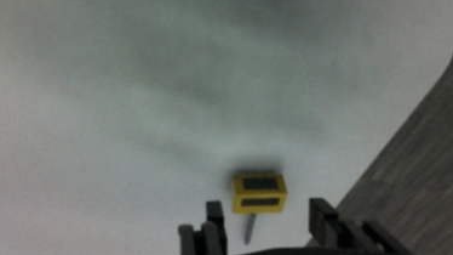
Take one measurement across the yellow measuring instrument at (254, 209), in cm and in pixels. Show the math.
Physical span ≈ 3.0 cm
Opposite edges: (232, 210), (283, 208)
Span in the image = sqrt((283 - 232)^2 + (210 - 208)^2) = 51 px
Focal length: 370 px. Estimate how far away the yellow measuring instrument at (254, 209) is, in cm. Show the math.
Distance from the camera = focal length * physical span / span in the image = 370 * 3.0 / 51 = 21.8 cm
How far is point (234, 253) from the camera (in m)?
0.270
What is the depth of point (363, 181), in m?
1.353
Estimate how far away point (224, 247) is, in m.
0.160
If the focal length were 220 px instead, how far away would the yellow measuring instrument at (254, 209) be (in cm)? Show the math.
Distance from the camera = focal length * physical span / span in the image = 220 * 3.0 / 51 = 12.9 cm
